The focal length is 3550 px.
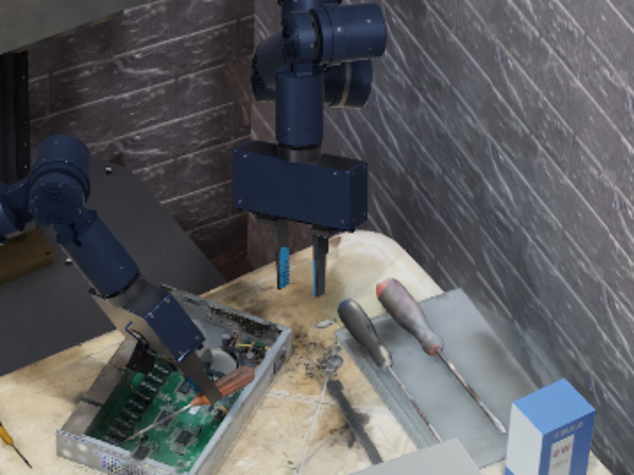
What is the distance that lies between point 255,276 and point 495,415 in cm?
37.9

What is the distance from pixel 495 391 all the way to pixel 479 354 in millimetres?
66

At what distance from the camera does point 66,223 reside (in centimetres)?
403.5

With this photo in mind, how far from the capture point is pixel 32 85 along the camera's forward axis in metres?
5.04

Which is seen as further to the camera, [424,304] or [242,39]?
[242,39]

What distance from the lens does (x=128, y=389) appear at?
4.33 m

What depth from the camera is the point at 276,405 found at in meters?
4.33

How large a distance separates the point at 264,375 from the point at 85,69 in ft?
2.95

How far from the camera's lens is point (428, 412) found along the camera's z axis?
4319 millimetres

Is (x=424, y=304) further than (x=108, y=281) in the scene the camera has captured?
Yes

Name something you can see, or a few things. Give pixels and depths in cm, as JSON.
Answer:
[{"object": "dark grey strip", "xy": [361, 435], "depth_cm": 428.1}, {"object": "blue white bulb carton", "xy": [553, 412], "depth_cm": 415.5}]

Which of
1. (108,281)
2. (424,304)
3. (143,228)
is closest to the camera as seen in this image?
(108,281)

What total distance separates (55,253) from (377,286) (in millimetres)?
645

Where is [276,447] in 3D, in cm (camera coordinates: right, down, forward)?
(-4.9, 25.3, 427.5)

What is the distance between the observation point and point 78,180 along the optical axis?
4041 millimetres

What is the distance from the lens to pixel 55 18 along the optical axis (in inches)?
168.91

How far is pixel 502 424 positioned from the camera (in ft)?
14.13

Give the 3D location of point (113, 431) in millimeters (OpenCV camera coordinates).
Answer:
(-244, 233, 4265)
